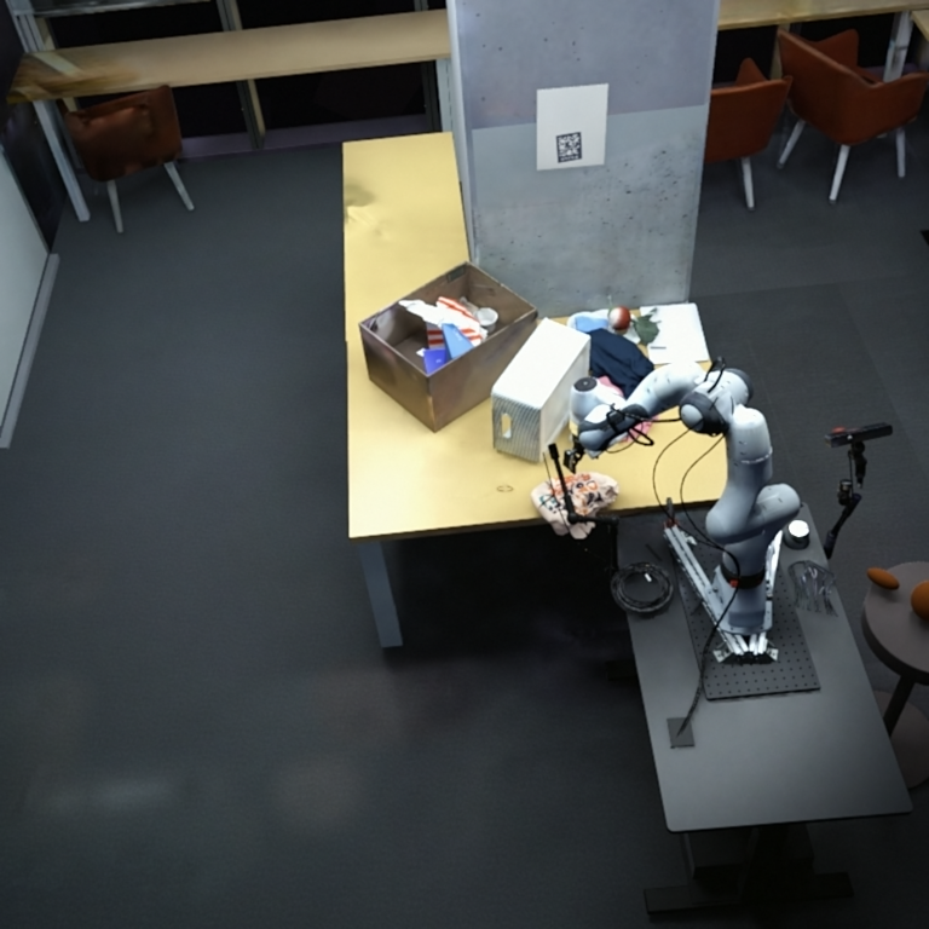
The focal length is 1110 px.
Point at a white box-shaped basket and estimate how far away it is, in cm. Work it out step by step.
Position in the image: (532, 410)
Edges: (510, 453), (563, 325)
Span in pixels = sqrt((563 - 510)^2 + (453 - 325)^2) = 139 px
Real span: about 44.5 cm
Depth = focal length * real span / span in pixels = 1110 * 44.5 / 139 = 355.4 cm
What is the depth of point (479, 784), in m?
3.633
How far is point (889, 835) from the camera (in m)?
3.428
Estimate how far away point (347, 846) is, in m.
3.526
